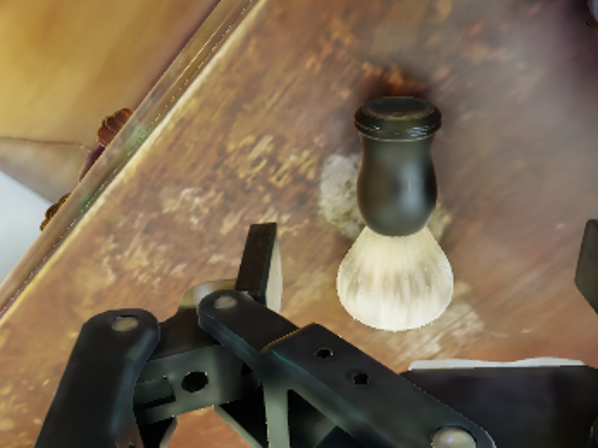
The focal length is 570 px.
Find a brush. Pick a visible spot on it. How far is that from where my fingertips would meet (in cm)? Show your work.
Where the fingertips would meet: at (425, 233), depth ≈ 17.4 cm
Brush: at (400, 242), depth ≈ 25.5 cm
Forward = object depth - fingertip depth = 25.5 - 17.4 = 8.1 cm
Right of the fingertips ≈ -0.2 cm
Down from the fingertips ≈ -0.1 cm
Total distance = √(forward² + right² + down²) = √(8.1² + (-0.2)² + (-0.1)²) = 8.1 cm
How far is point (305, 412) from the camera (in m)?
0.101
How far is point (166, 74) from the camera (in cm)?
24.9
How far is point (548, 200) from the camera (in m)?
0.288
